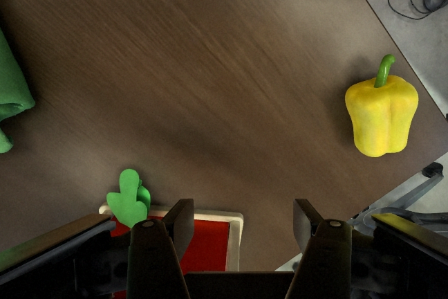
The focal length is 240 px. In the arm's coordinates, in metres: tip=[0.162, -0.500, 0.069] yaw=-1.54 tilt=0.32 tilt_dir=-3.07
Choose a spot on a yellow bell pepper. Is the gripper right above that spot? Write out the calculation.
Yellow bell pepper: at (396, 103)
Where the gripper would land: (243, 151)
Offset right in the picture: about 0.105 m
Offset up in the picture: about 0.056 m
Picture right, in the arm's axes = (cos(yaw), sin(yaw)) = (cos(-1.54), sin(-1.54)) = (0.031, -1.000)
Picture up, in the arm's axes = (-sin(yaw), cos(yaw)) = (1.000, 0.031)
Move = offset right * picture right + offset up * picture up = 0.105 * (0.031, -1.000) + 0.056 * (1.000, 0.031) = (0.059, -0.103) m
Goal = tip + move = (0.162, -0.500) + (0.059, -0.103) = (0.221, -0.603) m
Distance to move = sqrt(0.059^2 + (-0.103)^2) = 0.119 m
Lined up (within 0.02 m)? 0.119 >= 0.02, so no
